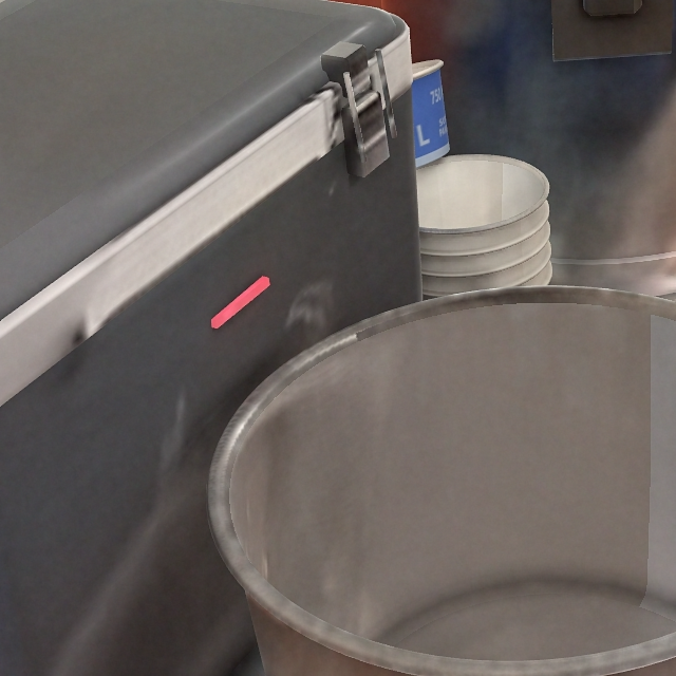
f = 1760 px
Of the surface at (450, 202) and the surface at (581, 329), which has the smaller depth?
The surface at (581, 329)
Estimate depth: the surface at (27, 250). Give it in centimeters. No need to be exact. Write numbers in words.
Ninety-four centimetres
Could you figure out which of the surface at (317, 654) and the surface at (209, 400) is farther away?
The surface at (209, 400)
